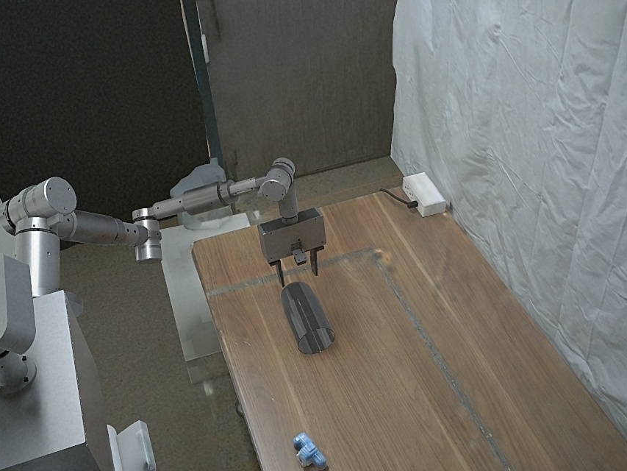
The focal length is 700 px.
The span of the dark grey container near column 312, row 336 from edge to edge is 0.1 m.
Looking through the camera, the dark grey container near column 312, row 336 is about 1.7 m away.
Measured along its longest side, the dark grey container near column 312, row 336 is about 0.2 m.
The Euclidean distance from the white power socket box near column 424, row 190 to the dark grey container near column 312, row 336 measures 0.6 m.
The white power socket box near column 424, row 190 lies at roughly 2.0 m from the camera.
